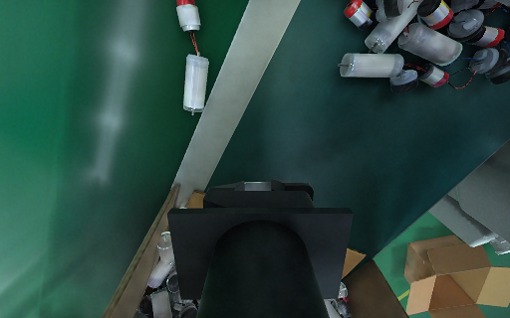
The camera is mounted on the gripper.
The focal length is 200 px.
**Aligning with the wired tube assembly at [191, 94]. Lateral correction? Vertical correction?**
I'd say 65 millimetres left and 93 millimetres up.

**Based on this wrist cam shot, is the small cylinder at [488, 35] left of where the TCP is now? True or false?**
False

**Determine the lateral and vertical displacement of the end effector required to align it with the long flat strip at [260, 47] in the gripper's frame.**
2 millimetres right and 137 millimetres up to line up with the long flat strip.

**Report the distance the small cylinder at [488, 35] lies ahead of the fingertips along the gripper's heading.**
About 8 millimetres.

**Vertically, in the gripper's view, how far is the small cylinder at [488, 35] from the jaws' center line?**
That's 144 millimetres up, gripper frame.

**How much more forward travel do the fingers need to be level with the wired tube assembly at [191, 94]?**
That'd be 8 millimetres.

